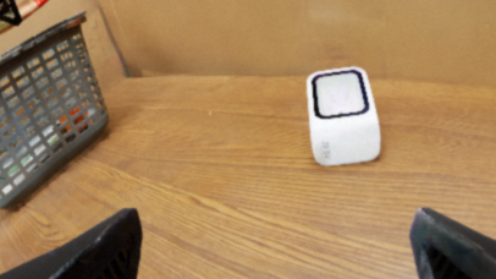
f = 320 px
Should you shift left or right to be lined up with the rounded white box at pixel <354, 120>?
Right
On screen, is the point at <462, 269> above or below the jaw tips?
Below
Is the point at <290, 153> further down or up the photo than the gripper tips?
Up
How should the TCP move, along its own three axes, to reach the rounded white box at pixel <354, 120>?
11.4 cm to the right, 8.8 cm down, 27.7 cm forward
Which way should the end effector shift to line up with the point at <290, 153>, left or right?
Right
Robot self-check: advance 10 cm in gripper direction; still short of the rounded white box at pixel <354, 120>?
Yes
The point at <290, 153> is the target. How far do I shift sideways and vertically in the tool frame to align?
3.7 cm to the right, 16.3 cm down
